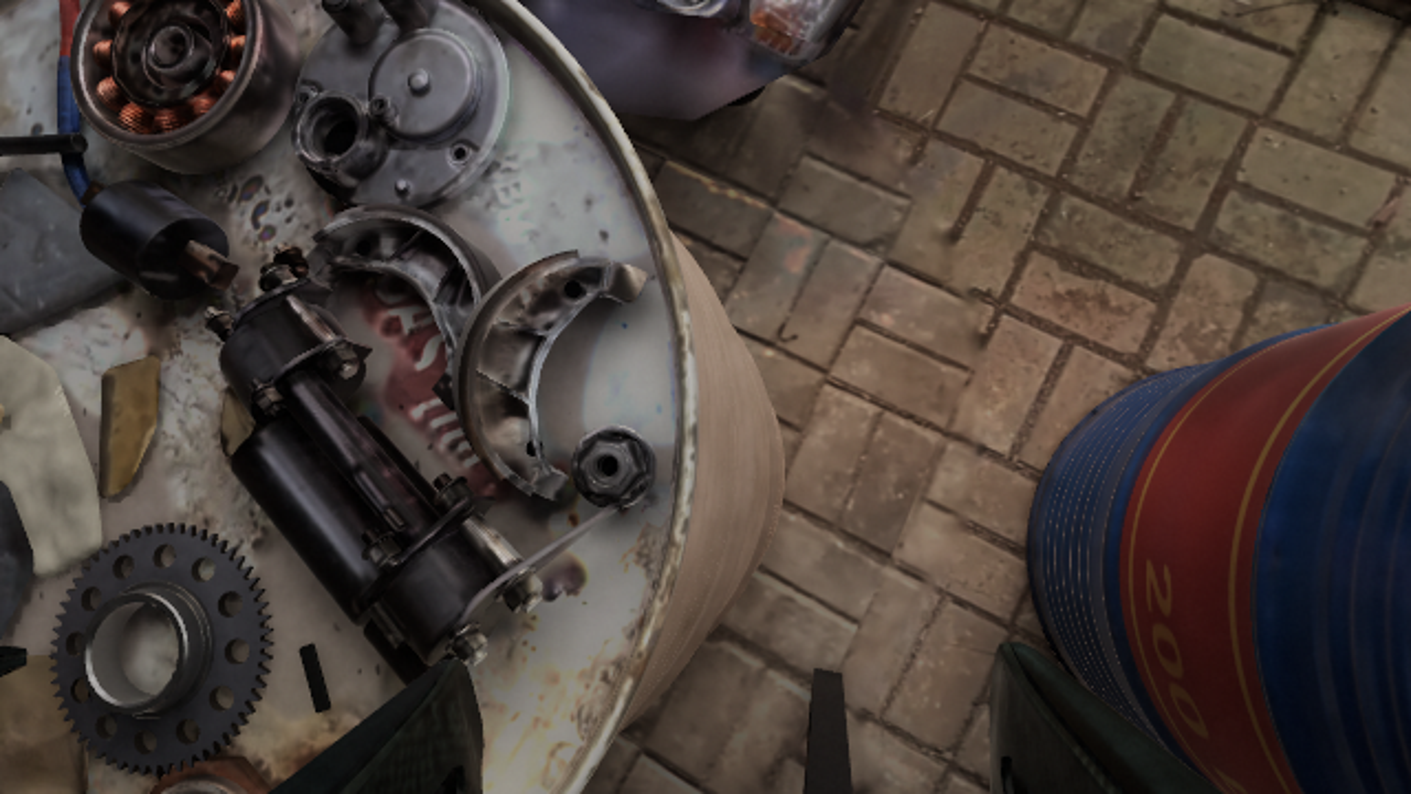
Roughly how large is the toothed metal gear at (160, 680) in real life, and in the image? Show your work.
True size: about 12.0 cm
Edge pixels: (160, 523), (160, 774)
Size in pixels = 774 - 523 = 251 px
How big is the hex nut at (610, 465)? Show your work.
True size: about 3.8 cm
Edge pixels: (571, 465), (656, 465)
Size in pixels = 656 - 571 = 85 px
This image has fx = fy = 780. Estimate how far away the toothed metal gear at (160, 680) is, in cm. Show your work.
Distance = focal length * true size / size in pixels = 780 * 12.0 / 251 = 37.3 cm
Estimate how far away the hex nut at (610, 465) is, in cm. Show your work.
Distance = focal length * true size / size in pixels = 780 * 3.8 / 85 = 34.9 cm
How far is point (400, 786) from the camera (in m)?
0.076
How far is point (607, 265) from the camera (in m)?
0.339
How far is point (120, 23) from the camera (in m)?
0.396
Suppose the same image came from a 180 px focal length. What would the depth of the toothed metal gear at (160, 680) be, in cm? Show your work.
Distance = focal length * true size / size in pixels = 180 * 12.0 / 251 = 8.6 cm
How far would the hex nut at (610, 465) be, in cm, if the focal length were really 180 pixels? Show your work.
Distance = focal length * true size / size in pixels = 180 * 3.8 / 85 = 8.0 cm
